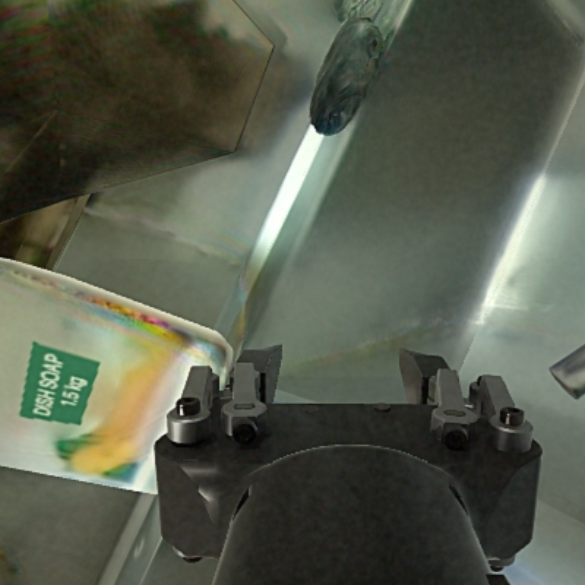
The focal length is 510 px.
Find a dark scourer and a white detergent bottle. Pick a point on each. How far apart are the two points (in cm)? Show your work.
Dark scourer: pixel (326, 108), depth ≈ 45.4 cm
White detergent bottle: pixel (43, 359), depth ≈ 37.8 cm
Difference across the image ≈ 30.0 cm
Depth difference = 45.4 - 37.8 = 7.6 cm
Straight-line distance = √(difference across the image² + depth difference²) = √(30.0² + 7.6²) = 30.9 cm
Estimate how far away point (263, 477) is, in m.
0.096
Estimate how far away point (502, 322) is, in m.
0.525
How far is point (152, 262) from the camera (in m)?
0.480
